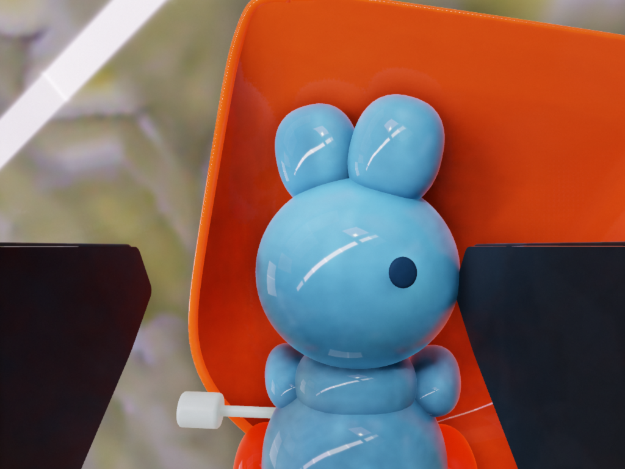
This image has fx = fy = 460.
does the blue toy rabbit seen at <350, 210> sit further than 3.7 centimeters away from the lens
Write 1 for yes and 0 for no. 1
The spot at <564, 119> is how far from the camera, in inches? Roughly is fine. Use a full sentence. The spot at <564, 119> is at a depth of 4 inches.
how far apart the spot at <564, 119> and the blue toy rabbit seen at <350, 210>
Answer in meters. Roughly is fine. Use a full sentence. The segment joining the spot at <564, 119> and the blue toy rabbit seen at <350, 210> has a length of 0.05 meters.
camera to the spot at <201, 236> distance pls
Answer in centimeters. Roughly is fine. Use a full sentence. In this image, the depth of the spot at <201, 236> is roughly 11 centimeters.
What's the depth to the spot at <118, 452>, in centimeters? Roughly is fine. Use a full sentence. From the viewpoint of this photo, the spot at <118, 452> is 15 centimeters away.
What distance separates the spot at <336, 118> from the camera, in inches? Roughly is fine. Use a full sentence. Along the camera's viewing axis, the spot at <336, 118> is 4 inches out.
